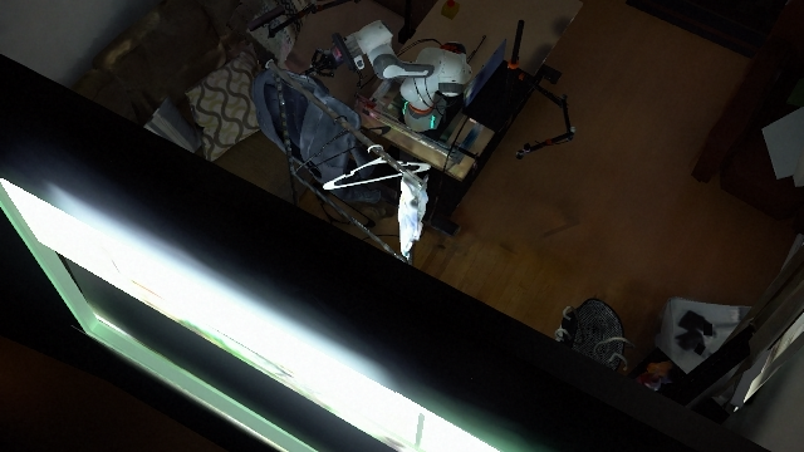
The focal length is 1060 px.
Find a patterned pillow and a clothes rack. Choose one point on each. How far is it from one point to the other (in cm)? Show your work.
Patterned pillow: pixel (225, 101), depth ≈ 506.5 cm
Clothes rack: pixel (285, 77), depth ≈ 396.4 cm
Gap across the image ≈ 41.0 cm
Depth gap = 506.5 - 396.4 = 110.1 cm
Straight-line distance = √(gap across the image² + depth gap²) = √(41.0² + 110.1²) = 117.5 cm
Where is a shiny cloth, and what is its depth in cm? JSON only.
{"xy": [407, 227], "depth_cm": 388.6}
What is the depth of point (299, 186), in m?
5.46
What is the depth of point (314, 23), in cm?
554.1
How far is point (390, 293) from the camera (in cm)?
225.9
